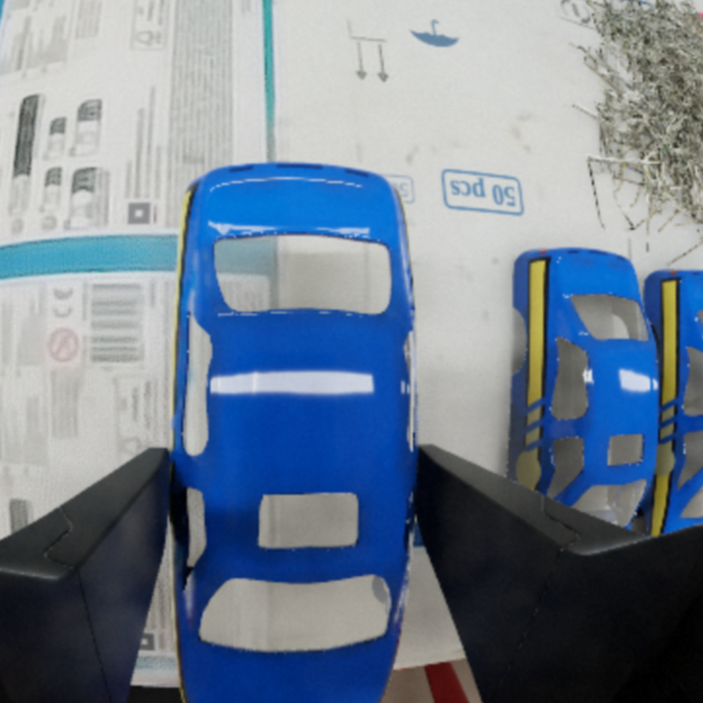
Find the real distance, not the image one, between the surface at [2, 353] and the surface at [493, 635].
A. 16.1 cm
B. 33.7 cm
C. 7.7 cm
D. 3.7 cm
A

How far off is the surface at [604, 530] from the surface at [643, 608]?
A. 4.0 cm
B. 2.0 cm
B

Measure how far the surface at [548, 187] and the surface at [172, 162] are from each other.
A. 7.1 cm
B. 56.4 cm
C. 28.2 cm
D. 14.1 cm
D

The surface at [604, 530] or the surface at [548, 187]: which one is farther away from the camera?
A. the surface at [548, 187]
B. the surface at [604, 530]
A

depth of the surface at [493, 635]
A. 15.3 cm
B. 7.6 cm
B

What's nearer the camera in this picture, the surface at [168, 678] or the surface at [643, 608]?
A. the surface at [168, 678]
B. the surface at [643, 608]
B

